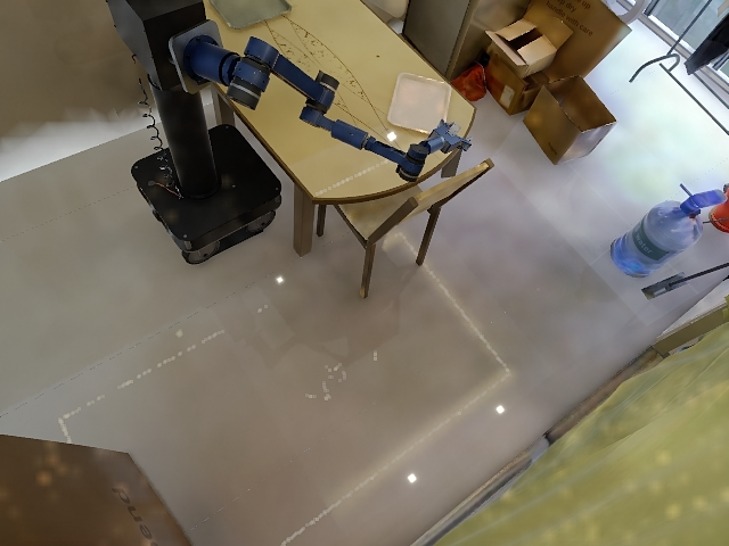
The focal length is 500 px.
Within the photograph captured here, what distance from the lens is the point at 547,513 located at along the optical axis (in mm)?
1119

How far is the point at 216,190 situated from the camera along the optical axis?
7.230ft

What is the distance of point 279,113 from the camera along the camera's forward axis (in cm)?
194.1

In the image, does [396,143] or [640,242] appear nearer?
[396,143]

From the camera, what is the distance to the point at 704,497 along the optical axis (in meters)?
0.724

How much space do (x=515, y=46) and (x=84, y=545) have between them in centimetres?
311.2

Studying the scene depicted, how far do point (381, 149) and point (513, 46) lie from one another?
6.274 feet

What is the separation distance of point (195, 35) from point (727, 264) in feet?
8.110

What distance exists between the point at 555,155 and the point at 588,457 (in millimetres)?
2157

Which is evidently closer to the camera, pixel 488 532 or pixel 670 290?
pixel 488 532

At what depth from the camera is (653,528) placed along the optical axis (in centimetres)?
73.3

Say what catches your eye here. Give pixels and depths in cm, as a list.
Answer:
- wooden chair (378,220): 212.9 cm
- blue water jug (658,226): 247.7 cm
- white tray (415,107): 204.9 cm
- open brown carton (583,123): 310.4 cm

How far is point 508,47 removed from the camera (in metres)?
2.968

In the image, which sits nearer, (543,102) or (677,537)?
(677,537)

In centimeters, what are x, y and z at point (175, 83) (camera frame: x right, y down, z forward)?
(-58.4, -58.7, 155.7)

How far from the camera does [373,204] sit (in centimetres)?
216.2

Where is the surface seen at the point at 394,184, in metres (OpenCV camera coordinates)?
(0.112, -0.326, 1.859)

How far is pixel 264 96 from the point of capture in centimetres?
197.1
